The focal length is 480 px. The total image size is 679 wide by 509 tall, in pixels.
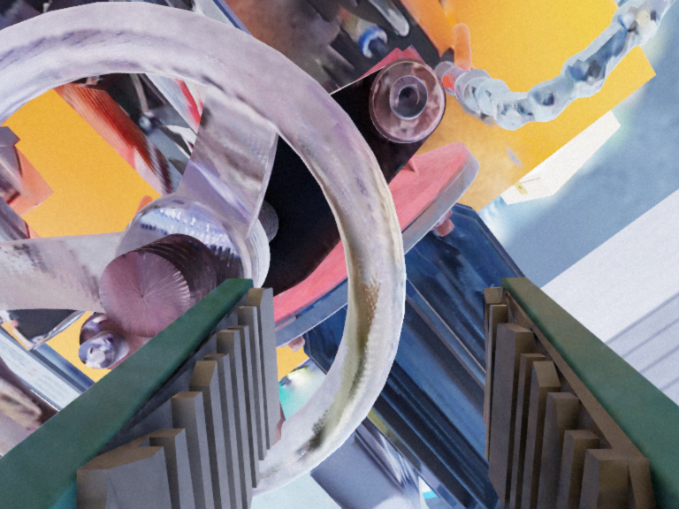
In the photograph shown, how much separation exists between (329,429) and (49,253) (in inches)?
3.08

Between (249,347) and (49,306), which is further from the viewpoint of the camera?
(49,306)

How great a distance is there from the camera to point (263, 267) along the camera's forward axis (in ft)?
0.448

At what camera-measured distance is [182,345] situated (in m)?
0.053

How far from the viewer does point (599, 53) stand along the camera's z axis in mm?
193

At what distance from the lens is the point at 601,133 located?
1.704ft

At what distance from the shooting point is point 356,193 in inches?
3.83

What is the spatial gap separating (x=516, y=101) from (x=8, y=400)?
0.208 m

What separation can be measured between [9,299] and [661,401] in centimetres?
13.3

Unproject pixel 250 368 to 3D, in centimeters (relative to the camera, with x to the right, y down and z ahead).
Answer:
(-1.1, 1.4, 6.3)

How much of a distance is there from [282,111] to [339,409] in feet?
0.215

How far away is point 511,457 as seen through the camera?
5.5cm

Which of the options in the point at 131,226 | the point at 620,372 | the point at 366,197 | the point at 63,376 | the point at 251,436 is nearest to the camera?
the point at 620,372

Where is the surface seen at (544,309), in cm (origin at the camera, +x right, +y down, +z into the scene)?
(2.6, 0.7, 5.9)

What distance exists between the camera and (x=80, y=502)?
34 millimetres

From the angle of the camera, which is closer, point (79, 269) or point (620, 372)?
point (620, 372)

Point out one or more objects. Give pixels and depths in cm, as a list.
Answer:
- metal handwheel [3, 416]: 12.0 cm

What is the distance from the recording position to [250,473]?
6.2cm
